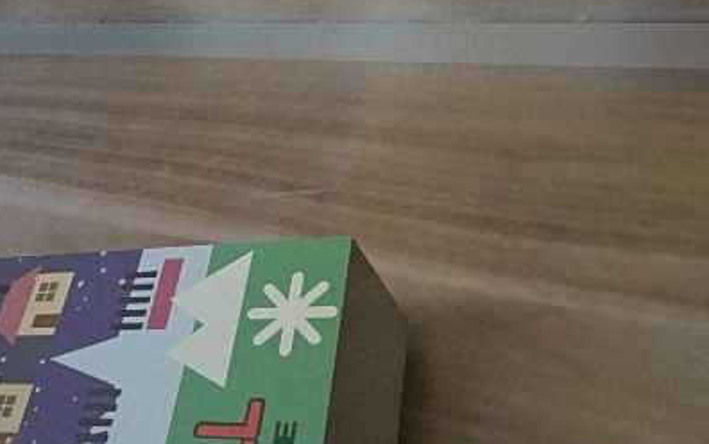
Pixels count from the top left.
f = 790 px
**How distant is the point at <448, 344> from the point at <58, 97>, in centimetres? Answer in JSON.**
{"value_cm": 21.0}

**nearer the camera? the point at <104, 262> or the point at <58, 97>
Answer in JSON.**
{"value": "point at <104, 262>"}

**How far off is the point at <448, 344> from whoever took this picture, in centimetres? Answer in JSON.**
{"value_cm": 21.8}

